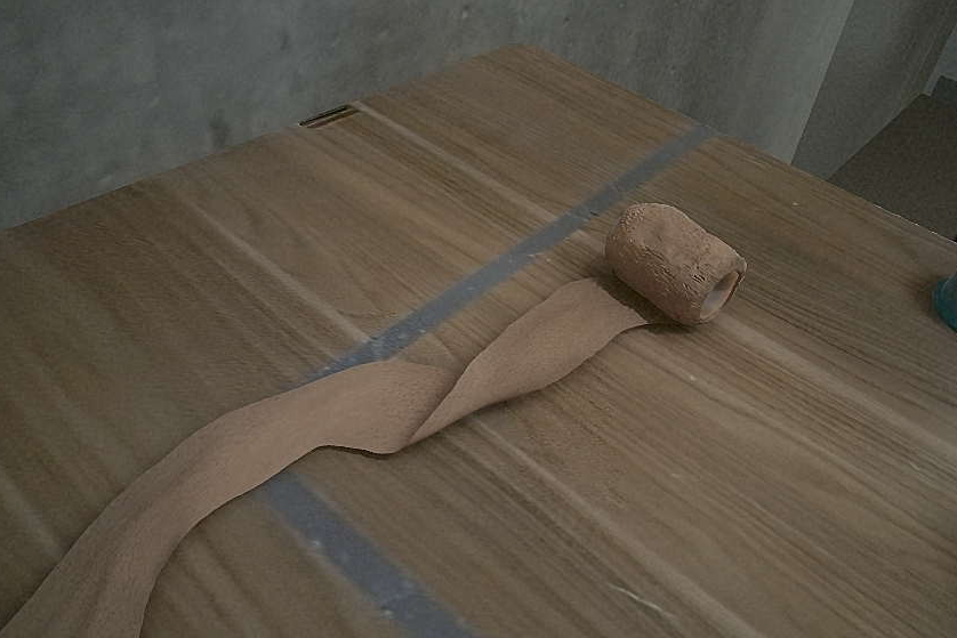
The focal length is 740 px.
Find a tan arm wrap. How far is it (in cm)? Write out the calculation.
Pixel: (247, 441)
Opposite edges: (8, 622), (709, 233)
Span in the image = sqrt((709 - 8)^2 + (622 - 233)^2) = 802 px
Physical span ≈ 37.2 cm
Distance = focal length * physical span / span in the image = 740 * 37.2 / 802 = 34.3 cm
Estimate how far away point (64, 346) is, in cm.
38.9
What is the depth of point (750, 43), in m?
1.26
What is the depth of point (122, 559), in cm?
29.9
